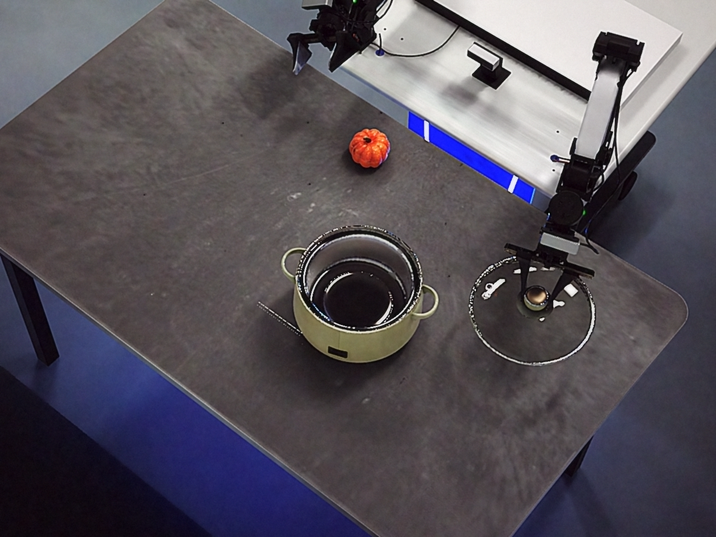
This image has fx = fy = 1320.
The depth at the orange pumpkin seen at (368, 154) is 2.74 m.
In terms of distance to the camera, between the pale green pot seen at (354, 306) and the spot at pixel (213, 20) the larger belongs to the spot at pixel (213, 20).
The orange pumpkin seen at (368, 154) lies at a distance from the spot at pixel (213, 20) of about 0.54 m.
The segment joining the spot at pixel (159, 253) and the pale green pot seen at (354, 306) has a length of 0.42 m.
In camera coordinates, the spot at pixel (617, 283) has a depth of 2.65 m.
